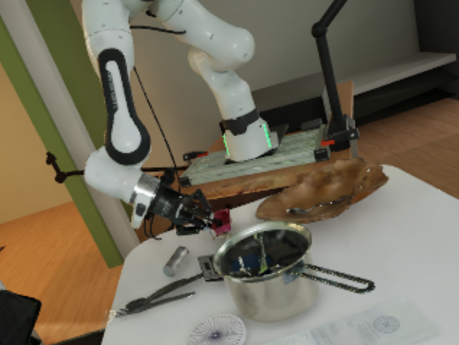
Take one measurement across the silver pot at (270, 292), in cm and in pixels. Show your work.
True size ≈ 17.3 cm
Opposite edges: (275, 221), (306, 310)
Apparent size = √((306 − 275)² + (310 − 221)²) = 94 px
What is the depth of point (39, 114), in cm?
235.3
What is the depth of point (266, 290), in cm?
59.9
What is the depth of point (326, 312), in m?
0.616
